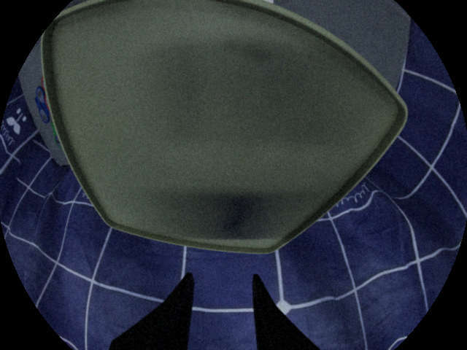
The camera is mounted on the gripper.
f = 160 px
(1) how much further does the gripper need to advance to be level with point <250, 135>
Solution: 0.011 meters.
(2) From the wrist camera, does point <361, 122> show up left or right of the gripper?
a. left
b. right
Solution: b
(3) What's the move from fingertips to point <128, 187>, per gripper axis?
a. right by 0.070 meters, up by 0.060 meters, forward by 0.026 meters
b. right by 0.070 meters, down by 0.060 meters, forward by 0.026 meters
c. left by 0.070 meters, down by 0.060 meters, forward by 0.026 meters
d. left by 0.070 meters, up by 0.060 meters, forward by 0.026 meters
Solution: d
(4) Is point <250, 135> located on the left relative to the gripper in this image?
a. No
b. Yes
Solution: a
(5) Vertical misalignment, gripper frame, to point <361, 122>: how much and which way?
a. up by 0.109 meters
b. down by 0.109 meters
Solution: a
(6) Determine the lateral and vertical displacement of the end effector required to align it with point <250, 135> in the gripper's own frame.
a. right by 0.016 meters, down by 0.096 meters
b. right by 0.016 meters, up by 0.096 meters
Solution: b
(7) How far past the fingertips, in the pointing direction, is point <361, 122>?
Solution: 0.005 meters.
